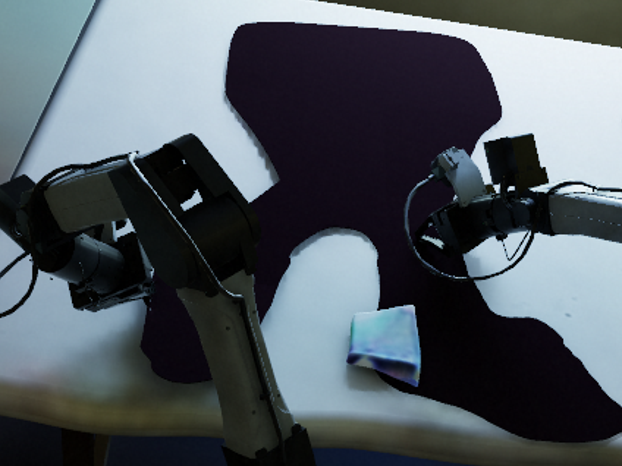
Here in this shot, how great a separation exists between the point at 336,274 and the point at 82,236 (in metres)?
0.395

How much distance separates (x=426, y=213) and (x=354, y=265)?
0.528 ft

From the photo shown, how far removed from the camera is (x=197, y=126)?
1850 mm

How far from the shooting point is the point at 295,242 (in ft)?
5.538

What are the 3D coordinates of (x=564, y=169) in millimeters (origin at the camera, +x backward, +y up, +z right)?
(-1893, 100, 395)

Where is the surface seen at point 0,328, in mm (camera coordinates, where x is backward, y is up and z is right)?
(-1530, -119, -377)

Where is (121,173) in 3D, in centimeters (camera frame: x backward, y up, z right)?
(-113.6, 5.3, -17.1)

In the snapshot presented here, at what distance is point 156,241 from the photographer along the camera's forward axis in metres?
1.143

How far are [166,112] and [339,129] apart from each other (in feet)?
0.848

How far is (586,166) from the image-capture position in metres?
1.906

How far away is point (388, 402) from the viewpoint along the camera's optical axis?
151.9cm

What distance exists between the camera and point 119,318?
156.4 centimetres

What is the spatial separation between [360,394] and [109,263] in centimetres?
34.7

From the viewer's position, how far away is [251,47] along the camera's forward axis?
2.003 metres

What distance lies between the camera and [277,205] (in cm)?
173.4

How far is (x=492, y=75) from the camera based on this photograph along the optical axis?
204.4cm

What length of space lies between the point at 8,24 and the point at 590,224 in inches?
39.03
